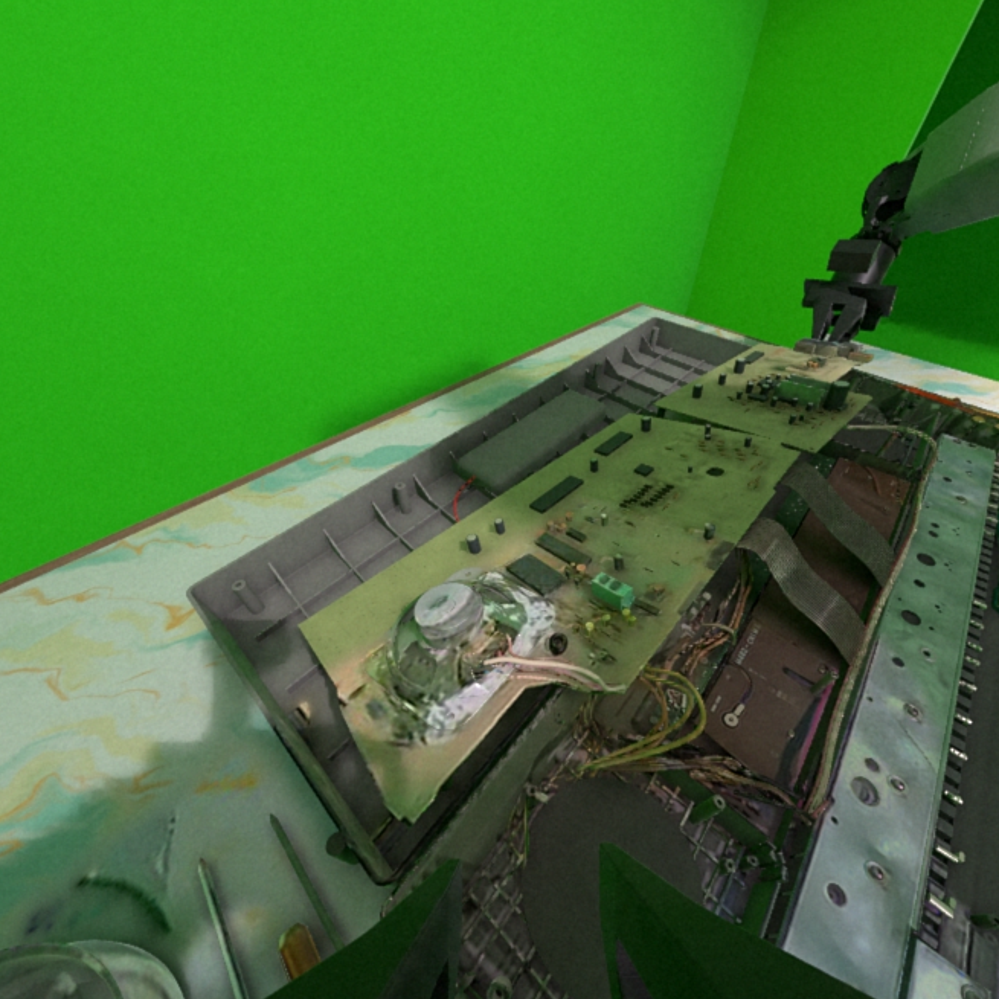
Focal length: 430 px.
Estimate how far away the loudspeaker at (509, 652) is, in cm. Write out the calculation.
Physical size ≈ 9.7 cm
Endpoints: (434, 728), (553, 610)
Size in pixels = √((553 − 434)² + (728 − 610)²) = 168 px
Depth = focal length × physical size / size in pixels = 430 × 9.7 / 168 = 24.8 cm
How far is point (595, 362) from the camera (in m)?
0.592
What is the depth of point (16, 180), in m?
0.375
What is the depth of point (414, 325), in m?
0.717
